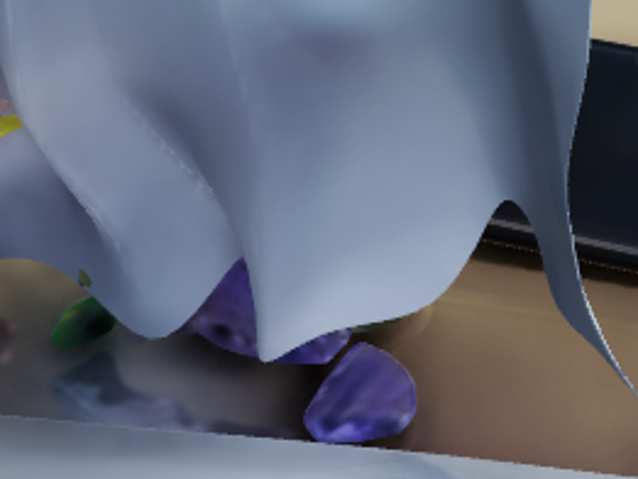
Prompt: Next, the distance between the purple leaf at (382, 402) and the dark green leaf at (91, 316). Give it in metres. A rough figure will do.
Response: 0.1

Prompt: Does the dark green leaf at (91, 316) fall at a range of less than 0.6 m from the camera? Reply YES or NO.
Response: NO

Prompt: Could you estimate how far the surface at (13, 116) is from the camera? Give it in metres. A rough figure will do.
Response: 1.3

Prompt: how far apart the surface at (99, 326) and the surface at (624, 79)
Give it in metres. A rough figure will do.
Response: 0.2

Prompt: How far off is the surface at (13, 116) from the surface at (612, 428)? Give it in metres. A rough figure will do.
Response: 0.2

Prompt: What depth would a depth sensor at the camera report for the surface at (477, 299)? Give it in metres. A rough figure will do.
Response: 1.3

